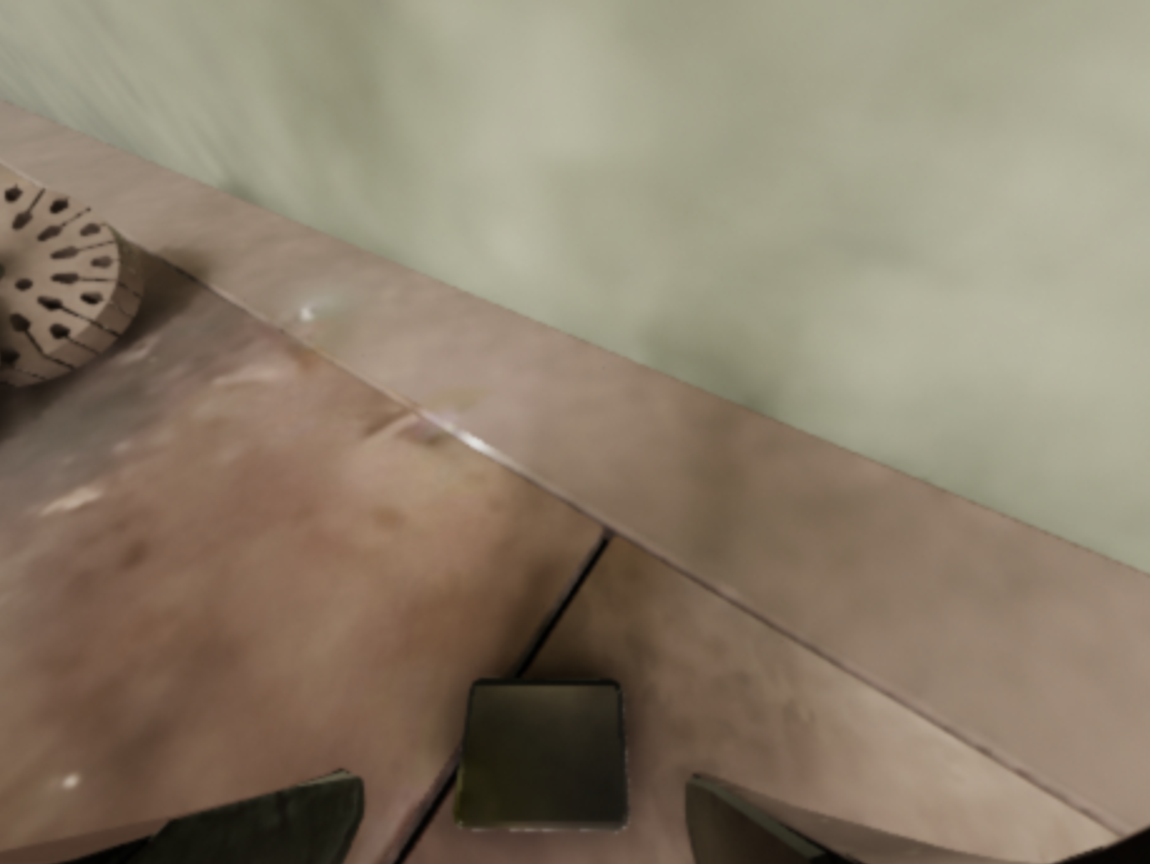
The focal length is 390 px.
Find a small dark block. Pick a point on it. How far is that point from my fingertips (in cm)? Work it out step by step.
Where the fingertips would meet: pixel (519, 764), depth ≈ 9.0 cm
Small dark block: pixel (541, 769), depth ≈ 10.3 cm
Ahead = object depth − fingertip depth = 10.3 − 9.0 = 1.3 cm
Right of the fingertips ≈ 0.4 cm
Down from the fingertips ≈ 1.2 cm
Straight-line distance = √(ahead² + right² + down²) = √(1.3² + 0.4² + 1.2²) = 1.8 cm
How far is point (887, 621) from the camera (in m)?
0.14
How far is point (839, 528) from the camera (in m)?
0.16
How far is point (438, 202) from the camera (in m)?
0.23
